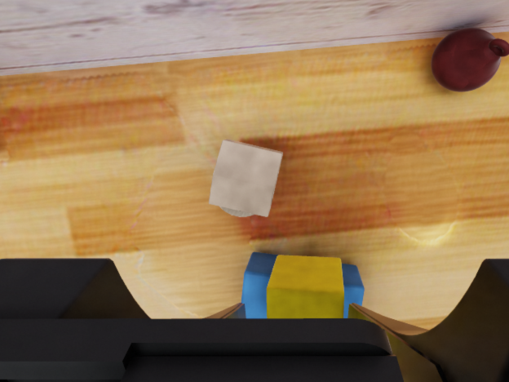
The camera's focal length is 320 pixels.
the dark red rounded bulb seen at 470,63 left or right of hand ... Right
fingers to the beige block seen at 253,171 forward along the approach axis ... 2.5 centimetres
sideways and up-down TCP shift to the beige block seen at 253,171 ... Left 2.0 centimetres and up 6.1 centimetres
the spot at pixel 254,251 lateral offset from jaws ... Left 2.6 centimetres
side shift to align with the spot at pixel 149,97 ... Left 8.5 centimetres
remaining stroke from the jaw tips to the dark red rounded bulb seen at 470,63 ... 4.8 centimetres
